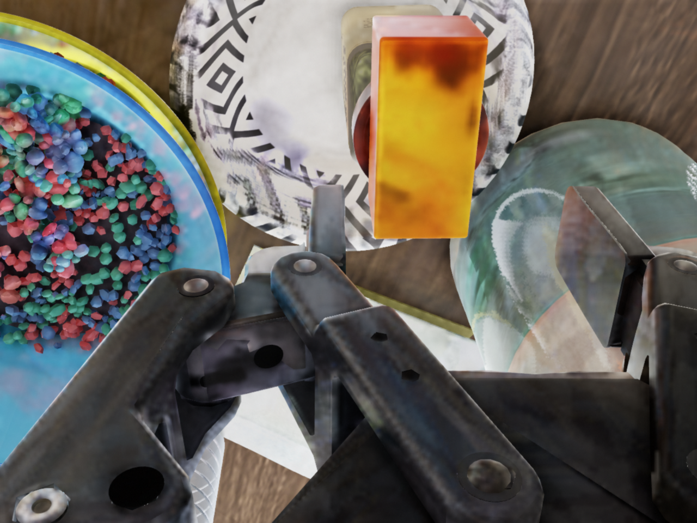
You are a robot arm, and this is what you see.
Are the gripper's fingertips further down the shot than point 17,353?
no
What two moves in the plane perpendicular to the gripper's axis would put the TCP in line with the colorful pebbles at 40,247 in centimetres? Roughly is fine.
15 centimetres to the left; 7 centimetres down
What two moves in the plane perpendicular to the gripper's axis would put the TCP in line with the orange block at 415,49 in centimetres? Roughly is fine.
1 centimetre to the left; 3 centimetres up
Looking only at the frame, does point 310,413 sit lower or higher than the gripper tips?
lower
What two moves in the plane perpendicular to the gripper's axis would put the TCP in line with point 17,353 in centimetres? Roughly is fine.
18 centimetres to the left; 13 centimetres down
